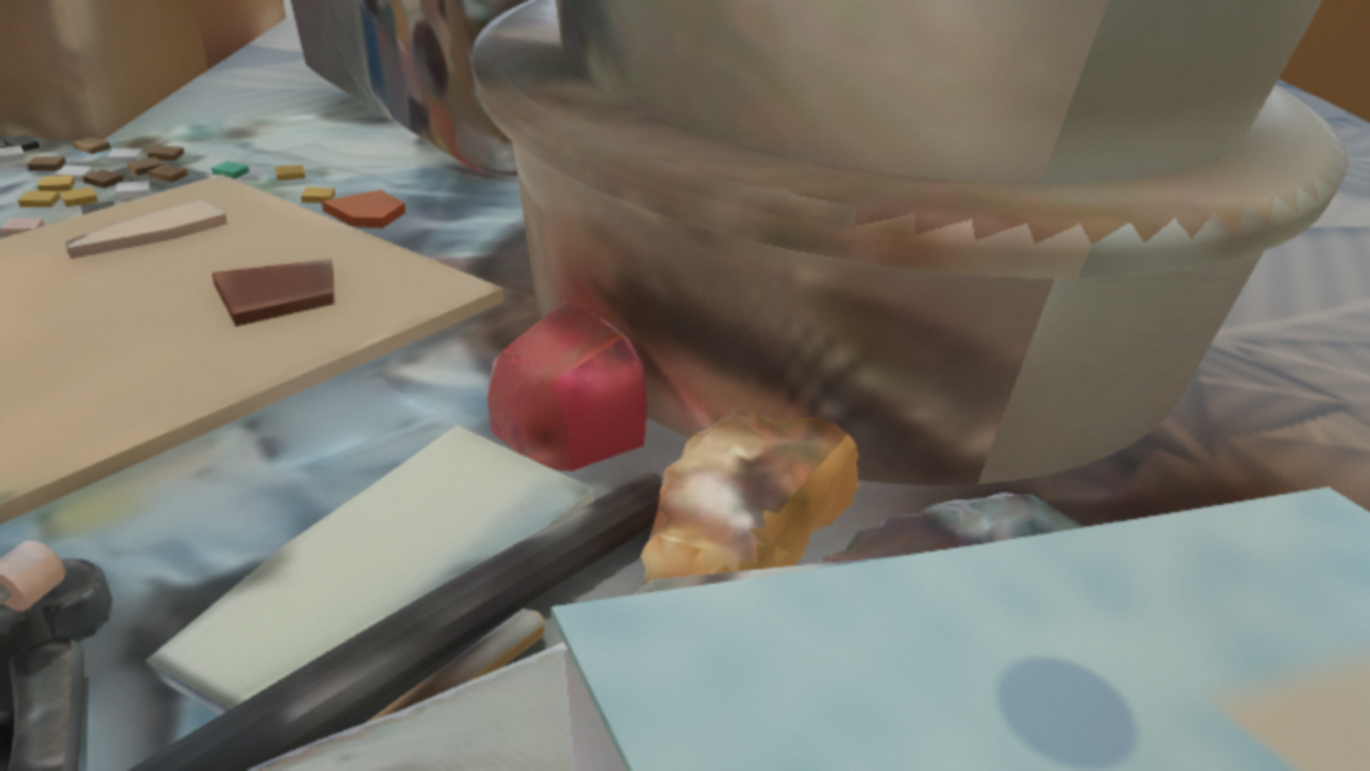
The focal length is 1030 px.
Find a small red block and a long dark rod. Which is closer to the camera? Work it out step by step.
Small red block: at (591, 382), depth ≈ 25.9 cm
Long dark rod: at (400, 655), depth ≈ 19.9 cm
Comparison: 19.9 < 25.9
Closer: long dark rod
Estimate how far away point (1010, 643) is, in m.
0.159
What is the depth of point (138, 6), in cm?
45.2
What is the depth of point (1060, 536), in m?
0.181
